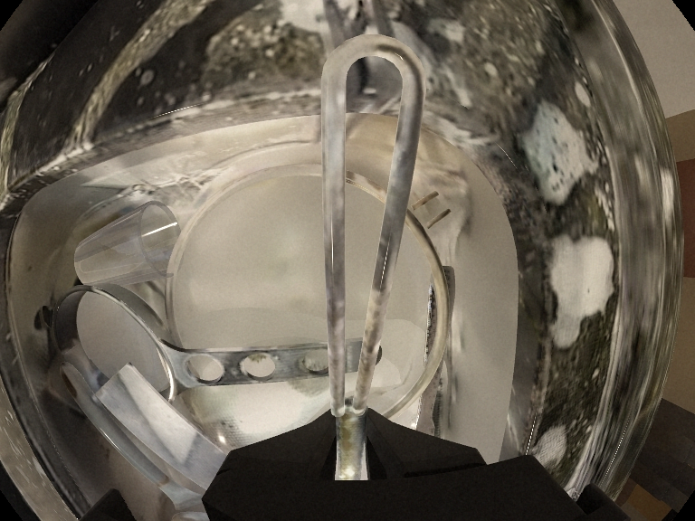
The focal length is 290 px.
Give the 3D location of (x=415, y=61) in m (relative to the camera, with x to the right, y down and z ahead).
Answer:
(0.015, -0.043, 0.050)

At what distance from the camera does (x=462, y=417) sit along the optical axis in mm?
163

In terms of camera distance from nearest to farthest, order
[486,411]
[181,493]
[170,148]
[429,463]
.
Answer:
[429,463]
[170,148]
[486,411]
[181,493]

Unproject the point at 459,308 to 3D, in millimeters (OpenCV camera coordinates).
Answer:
(70, 30, 168)

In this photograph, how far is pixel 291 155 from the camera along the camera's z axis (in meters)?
0.148

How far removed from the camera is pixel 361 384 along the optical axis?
9.2 cm

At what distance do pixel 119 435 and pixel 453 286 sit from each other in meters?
0.278

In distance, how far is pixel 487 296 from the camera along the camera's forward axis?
0.447ft

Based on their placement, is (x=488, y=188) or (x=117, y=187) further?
(x=117, y=187)

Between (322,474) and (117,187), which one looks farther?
(117,187)

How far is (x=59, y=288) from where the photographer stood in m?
0.142

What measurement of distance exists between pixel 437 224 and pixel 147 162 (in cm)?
17.4

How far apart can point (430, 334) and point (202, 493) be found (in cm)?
27.9

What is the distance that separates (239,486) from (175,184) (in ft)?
0.572

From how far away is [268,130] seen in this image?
0.378 feet

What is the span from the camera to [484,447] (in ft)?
0.438

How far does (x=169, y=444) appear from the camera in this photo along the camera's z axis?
0.518ft
